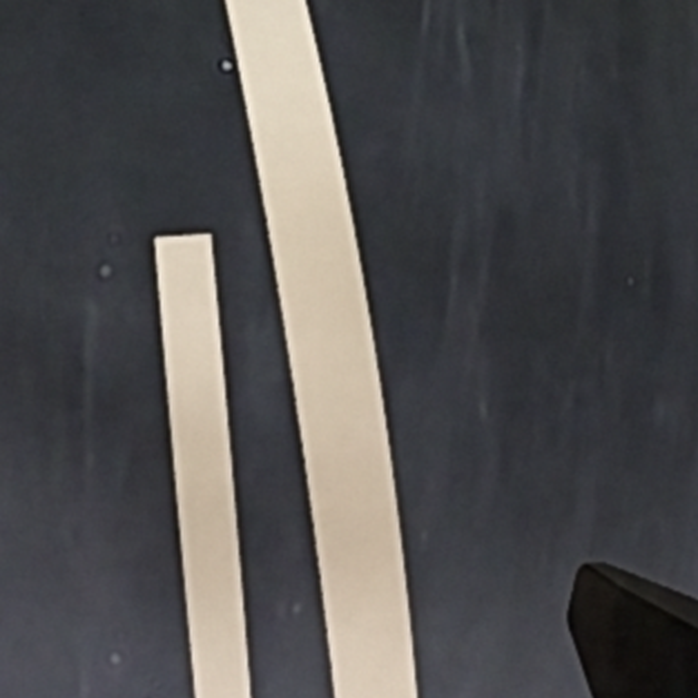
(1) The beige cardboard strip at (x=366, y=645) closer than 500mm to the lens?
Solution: yes
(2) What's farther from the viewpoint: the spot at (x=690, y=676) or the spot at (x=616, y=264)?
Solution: spot at (x=616, y=264)
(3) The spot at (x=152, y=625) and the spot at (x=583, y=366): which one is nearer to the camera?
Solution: spot at (x=152, y=625)
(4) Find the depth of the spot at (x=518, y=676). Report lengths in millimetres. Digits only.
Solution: 239
